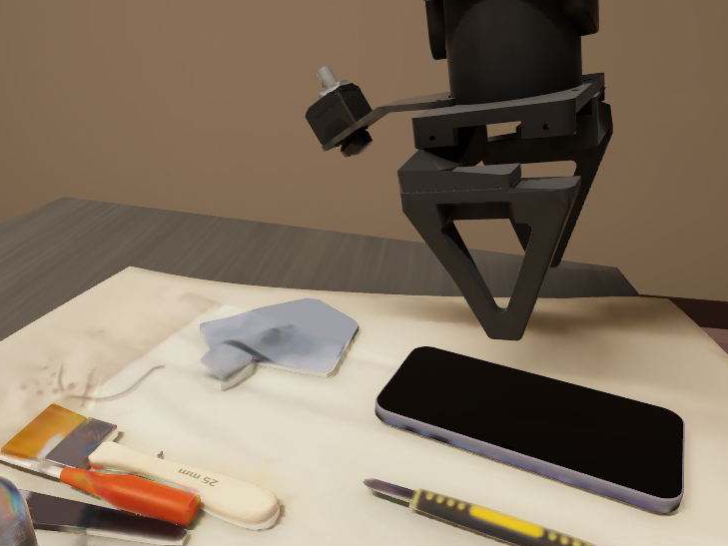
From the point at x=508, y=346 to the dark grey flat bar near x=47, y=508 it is 29.5 cm.
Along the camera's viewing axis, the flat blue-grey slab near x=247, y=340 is 41.5 cm out.
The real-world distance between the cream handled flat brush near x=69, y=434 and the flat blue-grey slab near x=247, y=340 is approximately 13.1 cm.
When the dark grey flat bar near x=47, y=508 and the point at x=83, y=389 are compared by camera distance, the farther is the point at x=83, y=389.
